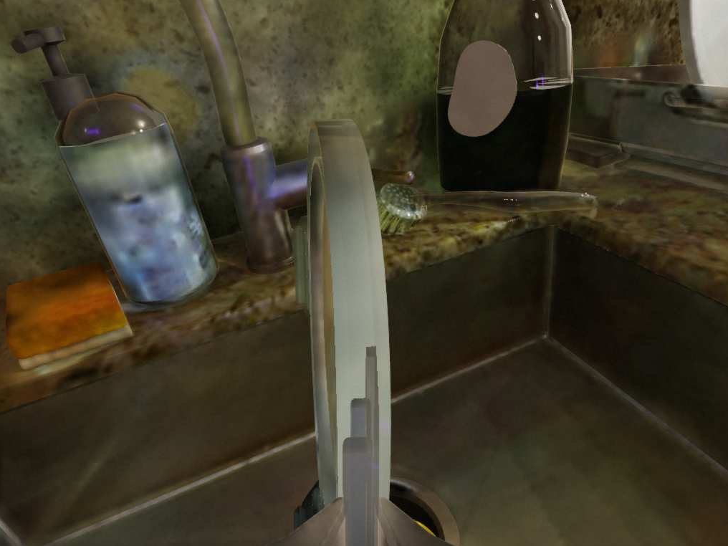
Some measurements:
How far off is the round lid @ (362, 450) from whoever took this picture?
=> 7.6cm
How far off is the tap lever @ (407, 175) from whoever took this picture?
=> 36.3cm
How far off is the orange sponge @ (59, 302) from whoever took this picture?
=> 34.8cm
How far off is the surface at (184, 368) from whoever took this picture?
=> 36.1cm
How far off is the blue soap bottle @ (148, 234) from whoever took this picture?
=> 34.6cm
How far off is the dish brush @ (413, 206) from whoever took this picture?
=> 43.1cm
